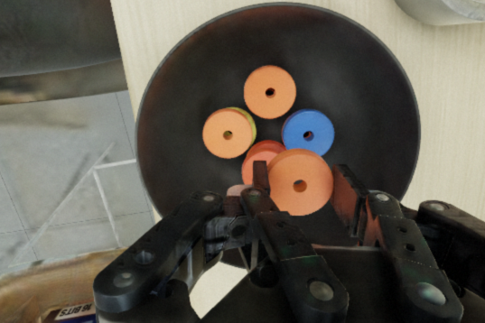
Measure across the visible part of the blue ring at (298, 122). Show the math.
Real size ≈ 3.7 cm
Edge pixels: (283, 126), (334, 135)
Size in the image = √((334 − 283)² + (135 − 126)²) = 52 px
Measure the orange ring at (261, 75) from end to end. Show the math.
Real size ≈ 3.6 cm
Edge pixels: (251, 110), (288, 73)
Size in the image = √((288 − 251)² + (110 − 73)²) = 52 px
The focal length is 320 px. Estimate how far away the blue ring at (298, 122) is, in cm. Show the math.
Depth = focal length × real size ÷ size in the image = 320 × 3.7 ÷ 52 = 22.8 cm
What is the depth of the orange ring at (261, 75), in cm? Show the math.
Depth = focal length × real size ÷ size in the image = 320 × 3.6 ÷ 52 = 22.2 cm
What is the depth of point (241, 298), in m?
0.077
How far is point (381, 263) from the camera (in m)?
0.092
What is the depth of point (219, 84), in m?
0.238
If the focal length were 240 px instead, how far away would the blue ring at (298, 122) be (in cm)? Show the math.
Depth = focal length × real size ÷ size in the image = 240 × 3.7 ÷ 52 = 17.1 cm
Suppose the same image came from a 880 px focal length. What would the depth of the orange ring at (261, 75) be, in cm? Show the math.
Depth = focal length × real size ÷ size in the image = 880 × 3.6 ÷ 52 = 60.9 cm
